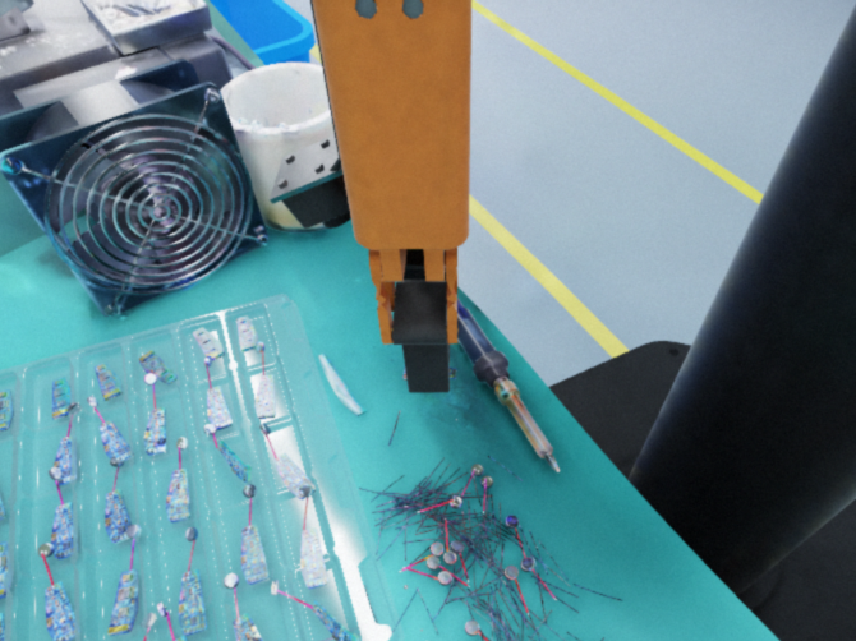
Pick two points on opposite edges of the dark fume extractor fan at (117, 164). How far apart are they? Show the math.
Real span: about 12.3 cm
Endpoints: (90, 87), (162, 293)
Apparent span = sqrt((162 - 90)^2 + (293 - 87)^2) = 218 px
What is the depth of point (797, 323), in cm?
32.0
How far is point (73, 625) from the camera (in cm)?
26.8
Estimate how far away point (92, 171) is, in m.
0.331
